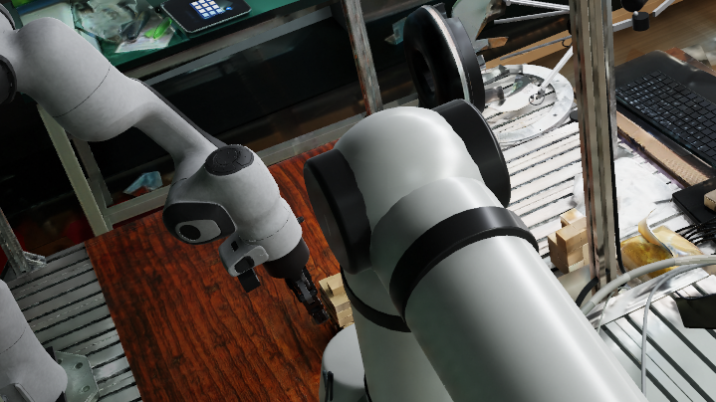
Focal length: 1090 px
The distance from the camera to the grey hose located at (603, 290) is 1.63 m.
The distance from the camera to the keyboard located at (662, 95) is 2.19 m.
The distance from the camera to pixel (668, 62) is 2.30 m.
